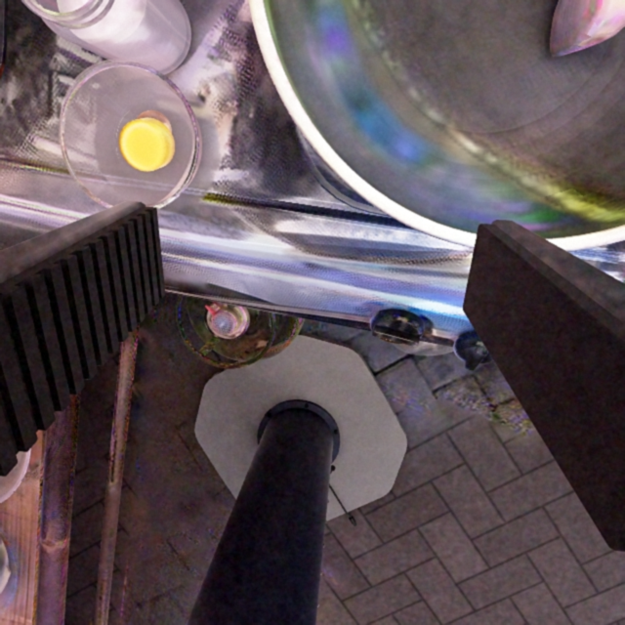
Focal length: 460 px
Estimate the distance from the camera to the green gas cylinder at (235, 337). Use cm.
84.4 cm

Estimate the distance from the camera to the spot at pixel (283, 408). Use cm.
115.0 cm

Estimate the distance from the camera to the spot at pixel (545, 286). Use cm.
6.6 cm

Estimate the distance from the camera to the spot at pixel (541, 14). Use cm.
25.2 cm

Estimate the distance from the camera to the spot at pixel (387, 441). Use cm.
115.8 cm

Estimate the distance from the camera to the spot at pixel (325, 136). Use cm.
21.4 cm

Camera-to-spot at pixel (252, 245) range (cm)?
33.7 cm

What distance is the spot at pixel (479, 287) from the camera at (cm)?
9.3 cm

